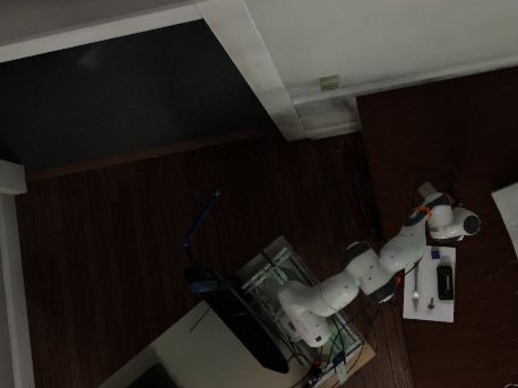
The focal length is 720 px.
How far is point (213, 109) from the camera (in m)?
3.985
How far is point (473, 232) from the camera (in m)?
2.597
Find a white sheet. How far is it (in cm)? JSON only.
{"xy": [437, 276], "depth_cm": 293.1}
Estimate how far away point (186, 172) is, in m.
3.956
